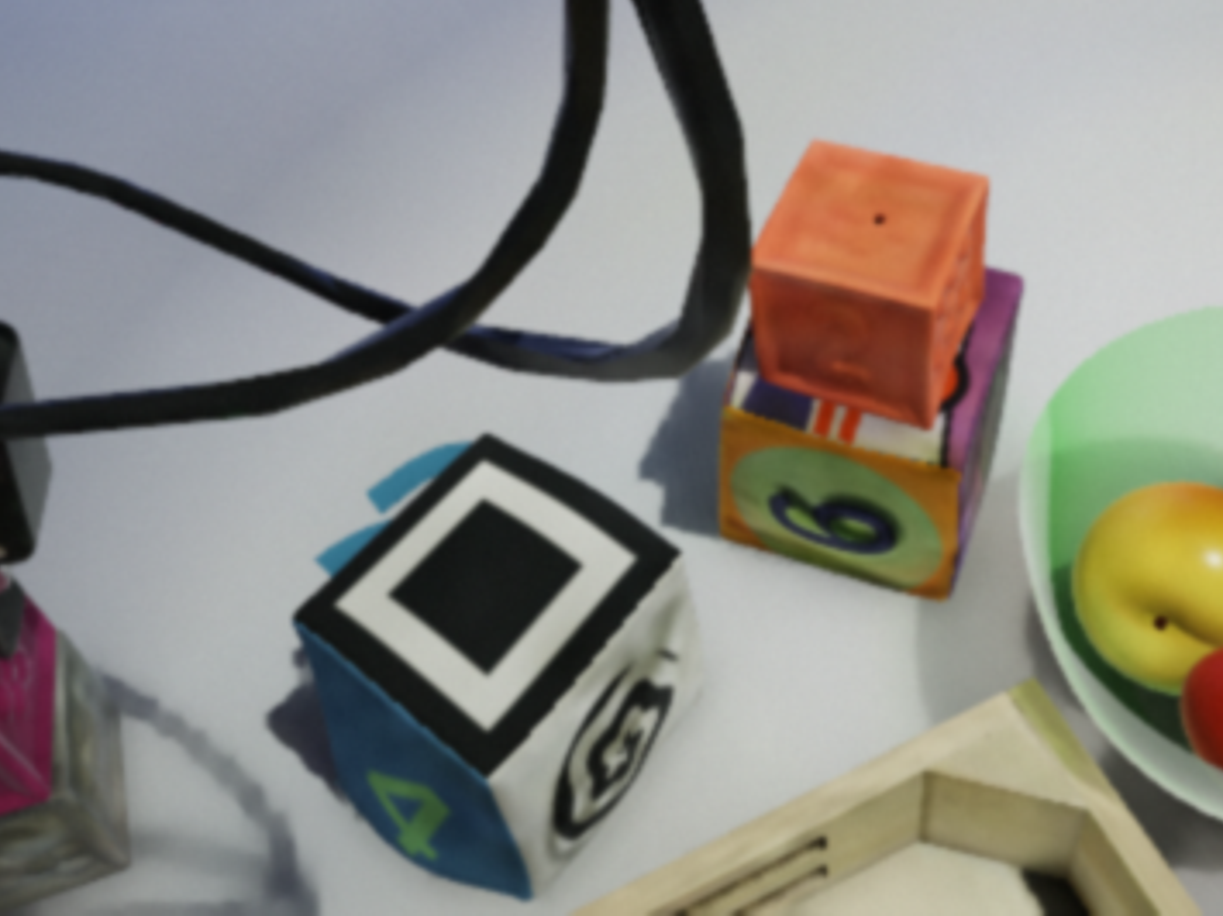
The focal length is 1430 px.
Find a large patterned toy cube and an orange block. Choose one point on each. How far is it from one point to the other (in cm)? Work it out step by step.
Large patterned toy cube: at (552, 638), depth ~ 37.2 cm
Orange block: at (869, 259), depth ~ 38.8 cm
Difference across the image ~ 13.0 cm
Depth difference = 38.8 - 37.2 = 1.6 cm
Straight-line distance = sqrt(difference across the image**2 + depth difference**2) = sqrt(13.0**2 + 1.6**2) = 13.1 cm
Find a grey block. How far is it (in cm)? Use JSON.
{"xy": [84, 824], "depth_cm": 39.8}
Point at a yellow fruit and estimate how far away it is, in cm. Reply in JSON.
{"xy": [1186, 552], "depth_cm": 38.6}
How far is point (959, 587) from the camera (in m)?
0.460
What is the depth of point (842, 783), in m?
0.366
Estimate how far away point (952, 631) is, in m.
0.449
